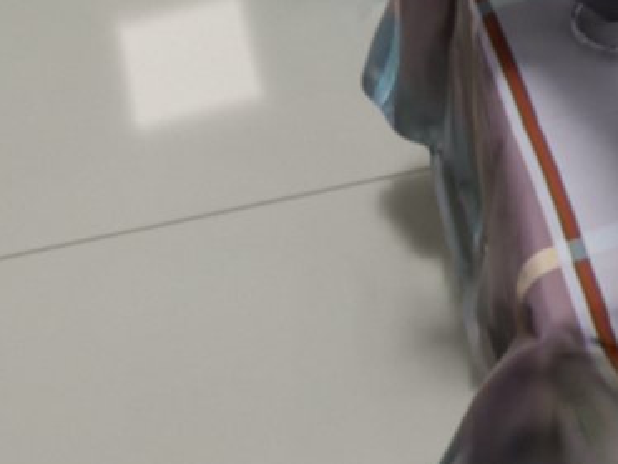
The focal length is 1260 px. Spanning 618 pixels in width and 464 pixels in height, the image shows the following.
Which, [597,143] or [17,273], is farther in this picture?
[17,273]

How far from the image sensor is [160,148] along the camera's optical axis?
54.77 inches

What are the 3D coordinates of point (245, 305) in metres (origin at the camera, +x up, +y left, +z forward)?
(-0.074, 0.065, 1.268)

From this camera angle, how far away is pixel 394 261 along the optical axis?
1268 millimetres

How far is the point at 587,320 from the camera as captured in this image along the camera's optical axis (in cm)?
72.9

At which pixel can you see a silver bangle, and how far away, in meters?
(613, 50), 0.828 meters

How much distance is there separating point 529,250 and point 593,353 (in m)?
0.073

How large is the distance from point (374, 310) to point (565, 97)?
0.467 meters

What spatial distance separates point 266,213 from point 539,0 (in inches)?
20.35

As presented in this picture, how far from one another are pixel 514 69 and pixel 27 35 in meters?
0.839

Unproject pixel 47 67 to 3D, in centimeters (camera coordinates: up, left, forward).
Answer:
(19.5, 31.1, 148.3)

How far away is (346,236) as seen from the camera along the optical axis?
1.292 m

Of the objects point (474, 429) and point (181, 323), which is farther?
point (181, 323)

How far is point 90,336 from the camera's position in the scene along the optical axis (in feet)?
4.186

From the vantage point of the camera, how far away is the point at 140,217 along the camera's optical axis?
134.6 cm

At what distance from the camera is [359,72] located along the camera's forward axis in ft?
4.609

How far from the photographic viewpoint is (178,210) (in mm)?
1343
